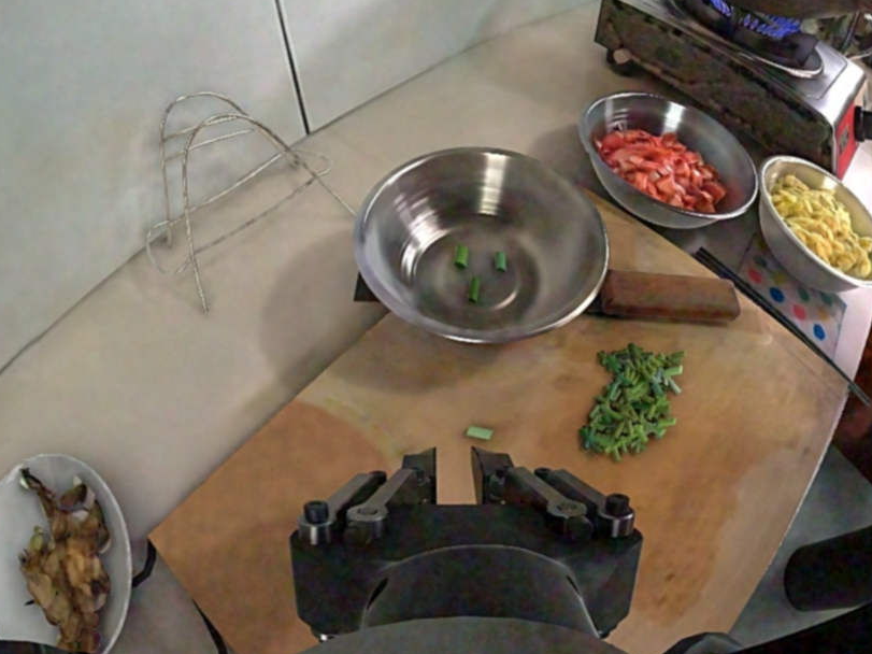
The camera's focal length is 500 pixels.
Operator: From this photo, how wide is the steel bowl seen at <534, 240>?
(A) 16 centimetres (B) 6 centimetres (C) 10 centimetres
Robot: A
